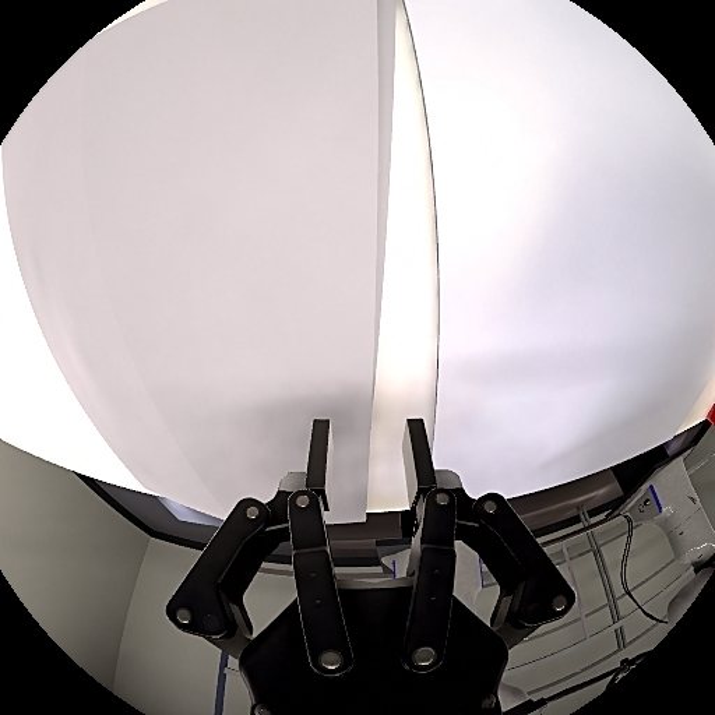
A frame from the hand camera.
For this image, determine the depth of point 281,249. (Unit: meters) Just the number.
0.130
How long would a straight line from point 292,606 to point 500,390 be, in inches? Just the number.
7.2
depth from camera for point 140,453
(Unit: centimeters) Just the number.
24.0
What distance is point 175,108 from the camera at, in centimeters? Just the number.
7.9
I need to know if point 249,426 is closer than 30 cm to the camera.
Yes
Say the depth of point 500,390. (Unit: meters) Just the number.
0.188
